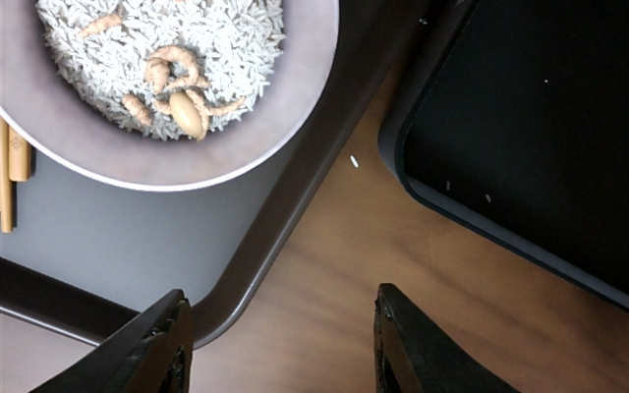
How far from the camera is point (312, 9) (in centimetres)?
17.1

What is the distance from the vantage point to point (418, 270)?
0.252 meters

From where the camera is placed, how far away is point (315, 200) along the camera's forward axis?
0.228 meters

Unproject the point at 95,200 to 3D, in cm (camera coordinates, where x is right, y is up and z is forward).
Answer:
(-9.6, -0.2, 20.1)

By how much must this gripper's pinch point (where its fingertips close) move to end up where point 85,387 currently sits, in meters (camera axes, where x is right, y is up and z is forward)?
(-0.020, 0.002, -0.042)

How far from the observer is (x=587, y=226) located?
265 millimetres

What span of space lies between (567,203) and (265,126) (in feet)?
0.599

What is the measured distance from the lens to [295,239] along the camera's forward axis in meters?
0.231

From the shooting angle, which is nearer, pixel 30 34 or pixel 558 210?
pixel 30 34

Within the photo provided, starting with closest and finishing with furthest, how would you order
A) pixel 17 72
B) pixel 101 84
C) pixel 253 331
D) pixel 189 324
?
pixel 189 324
pixel 17 72
pixel 101 84
pixel 253 331

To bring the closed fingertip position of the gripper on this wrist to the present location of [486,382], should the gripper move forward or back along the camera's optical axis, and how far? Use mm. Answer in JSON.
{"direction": "back", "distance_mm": 41}

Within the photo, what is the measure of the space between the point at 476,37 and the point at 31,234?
0.732ft

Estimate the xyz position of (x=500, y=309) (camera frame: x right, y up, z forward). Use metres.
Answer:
(0.110, -0.067, 0.271)

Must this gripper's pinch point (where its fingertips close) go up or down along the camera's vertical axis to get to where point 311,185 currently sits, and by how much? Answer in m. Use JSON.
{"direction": "up", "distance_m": 0.030}

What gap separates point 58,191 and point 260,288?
103 mm

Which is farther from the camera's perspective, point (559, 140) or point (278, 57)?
point (559, 140)

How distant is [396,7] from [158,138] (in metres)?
0.118

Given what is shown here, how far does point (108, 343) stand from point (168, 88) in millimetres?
134

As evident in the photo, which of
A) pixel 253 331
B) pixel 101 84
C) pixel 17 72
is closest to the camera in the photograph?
pixel 17 72

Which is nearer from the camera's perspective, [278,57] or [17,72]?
[17,72]

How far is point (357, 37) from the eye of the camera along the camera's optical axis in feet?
0.683

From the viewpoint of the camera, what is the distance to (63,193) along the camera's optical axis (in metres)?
0.198

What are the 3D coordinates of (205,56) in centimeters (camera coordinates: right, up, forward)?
(-4.4, 5.7, 18.6)

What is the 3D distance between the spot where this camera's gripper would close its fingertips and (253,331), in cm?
15.1

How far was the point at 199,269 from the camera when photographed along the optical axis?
0.721ft

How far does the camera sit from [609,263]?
27.6 centimetres

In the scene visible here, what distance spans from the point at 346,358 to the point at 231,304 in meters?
0.081
